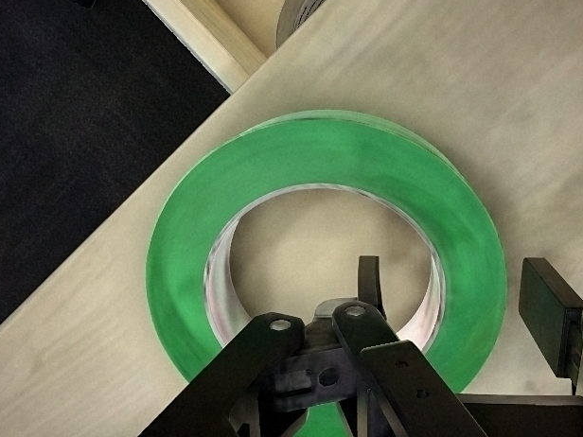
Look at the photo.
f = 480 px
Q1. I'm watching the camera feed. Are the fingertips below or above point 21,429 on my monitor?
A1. In the image, the fingertips are above point 21,429.

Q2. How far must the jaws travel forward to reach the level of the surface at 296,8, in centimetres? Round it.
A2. Roughly 12cm ahead of the tips.

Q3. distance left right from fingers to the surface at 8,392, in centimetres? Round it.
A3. 18cm left, approximately.

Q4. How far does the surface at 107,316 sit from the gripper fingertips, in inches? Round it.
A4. It's 5in.

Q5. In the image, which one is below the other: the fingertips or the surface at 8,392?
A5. In the image, the surface at 8,392 is below the fingertips.

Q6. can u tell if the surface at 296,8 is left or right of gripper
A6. left

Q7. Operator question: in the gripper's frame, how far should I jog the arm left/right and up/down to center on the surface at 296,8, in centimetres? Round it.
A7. You'd move 7cm left and 10cm up.

